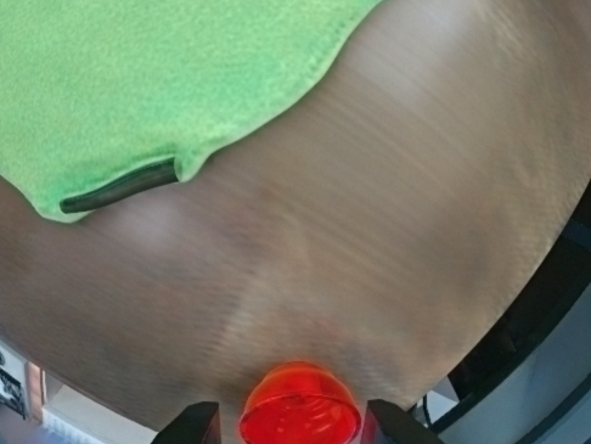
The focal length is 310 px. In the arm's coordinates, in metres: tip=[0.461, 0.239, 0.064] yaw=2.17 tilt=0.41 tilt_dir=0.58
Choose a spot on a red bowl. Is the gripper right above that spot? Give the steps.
Red bowl: pixel (319, 426)
Where the gripper would land: (290, 384)
Offset right in the image ≈ 0.014 m
Offset up in the image ≈ -0.017 m
Image right, in the arm's axes = (cos(yaw), sin(yaw)) = (cos(2.17), sin(2.17)) = (-0.564, 0.826)
Image up, in the arm's axes = (-sin(yaw), cos(yaw)) = (-0.826, -0.564)
Move = offset right · image right + offset up · image up = 0.014 · (-0.564, 0.826) + (-0.017) · (-0.826, -0.564) = (0.006, 0.021) m
Goal = tip + move = (0.461, 0.239) + (0.006, 0.021) = (0.467, 0.260) m
Distance to move = √(0.006² + 0.021²) = 0.022 m
Lined up (within 0.02 m)? 0.022 ≥ 0.02, so no
